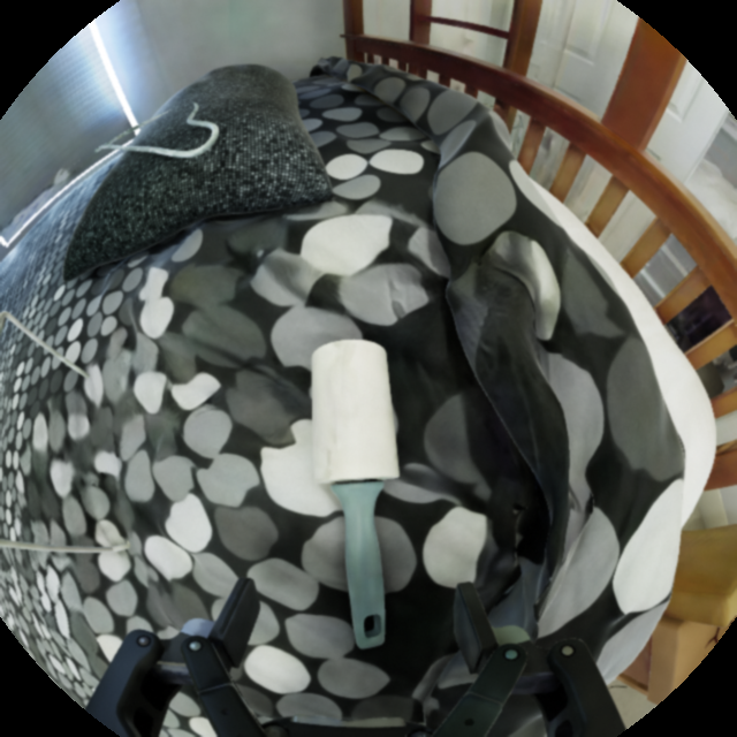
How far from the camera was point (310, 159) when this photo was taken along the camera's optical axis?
303 millimetres

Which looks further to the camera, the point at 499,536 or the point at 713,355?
the point at 713,355

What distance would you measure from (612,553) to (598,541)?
0.056ft

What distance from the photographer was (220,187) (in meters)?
0.289

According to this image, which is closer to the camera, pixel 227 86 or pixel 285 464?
pixel 285 464

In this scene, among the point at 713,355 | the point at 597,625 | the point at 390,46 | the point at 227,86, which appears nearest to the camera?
the point at 597,625

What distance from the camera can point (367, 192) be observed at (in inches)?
14.01

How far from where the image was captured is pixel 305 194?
1.036 ft

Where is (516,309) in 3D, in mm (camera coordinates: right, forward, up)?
(104, 195, 42)

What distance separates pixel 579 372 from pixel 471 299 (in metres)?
0.102

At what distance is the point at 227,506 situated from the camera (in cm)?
21.2

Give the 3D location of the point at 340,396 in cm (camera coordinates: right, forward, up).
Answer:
(-1.9, 20.9, -1.9)

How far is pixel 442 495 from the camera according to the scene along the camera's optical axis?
218mm

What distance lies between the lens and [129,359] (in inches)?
11.57

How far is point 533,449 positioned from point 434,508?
0.090 meters

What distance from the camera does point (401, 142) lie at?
437 mm

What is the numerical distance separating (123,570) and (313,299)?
347mm
